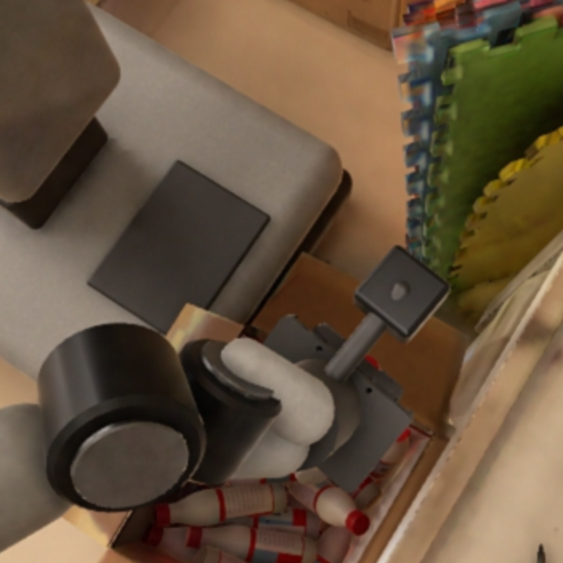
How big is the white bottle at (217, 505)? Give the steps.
True size ≈ 13.6 cm
Endpoints: (170, 512), (287, 496)
Size in the image = √((287 - 170)² + (512 - 496)²) = 118 px
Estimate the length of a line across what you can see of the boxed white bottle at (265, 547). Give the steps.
True size ≈ 13.5 cm
Endpoints: (202, 537), (315, 556)
Size in the image = √((315 - 202)² + (556 - 537)²) = 115 px
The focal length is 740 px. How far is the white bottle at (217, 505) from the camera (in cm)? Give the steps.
Distance = focal length · true size / size in the image = 740 · 13.6 / 118 = 85.3 cm
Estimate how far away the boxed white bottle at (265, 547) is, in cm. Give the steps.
Distance = focal length · true size / size in the image = 740 · 13.5 / 115 = 86.9 cm
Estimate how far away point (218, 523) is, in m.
0.885
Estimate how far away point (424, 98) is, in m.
0.656
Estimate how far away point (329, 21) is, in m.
1.232
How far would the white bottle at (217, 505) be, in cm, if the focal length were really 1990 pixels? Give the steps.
Distance = focal length · true size / size in the image = 1990 · 13.6 / 118 = 229.4 cm
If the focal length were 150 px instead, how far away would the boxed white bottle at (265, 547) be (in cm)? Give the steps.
Distance = focal length · true size / size in the image = 150 · 13.5 / 115 = 17.6 cm
